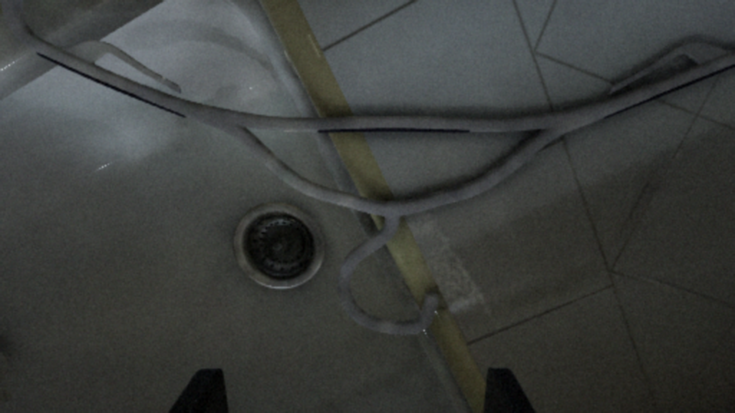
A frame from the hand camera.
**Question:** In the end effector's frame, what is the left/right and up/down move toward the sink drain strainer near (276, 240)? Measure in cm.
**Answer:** left by 11.3 cm, down by 6.4 cm

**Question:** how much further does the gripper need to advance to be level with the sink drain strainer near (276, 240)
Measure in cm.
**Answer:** about 30.5 cm

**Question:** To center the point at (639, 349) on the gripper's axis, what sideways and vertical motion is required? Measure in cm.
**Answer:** right by 20.0 cm, down by 7.4 cm

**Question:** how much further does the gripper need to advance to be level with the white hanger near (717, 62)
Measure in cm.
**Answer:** about 9.8 cm

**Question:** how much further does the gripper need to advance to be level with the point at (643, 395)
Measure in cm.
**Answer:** about 10.4 cm

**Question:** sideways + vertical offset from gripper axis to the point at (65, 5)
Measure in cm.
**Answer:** left by 17.9 cm, up by 15.4 cm

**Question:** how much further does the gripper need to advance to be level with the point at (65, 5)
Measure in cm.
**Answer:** about 12.4 cm

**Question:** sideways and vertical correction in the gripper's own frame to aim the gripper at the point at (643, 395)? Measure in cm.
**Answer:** right by 21.1 cm, down by 11.4 cm

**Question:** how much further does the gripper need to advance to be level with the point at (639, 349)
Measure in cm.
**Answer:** about 10.4 cm

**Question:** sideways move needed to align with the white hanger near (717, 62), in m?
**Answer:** right by 0.200 m

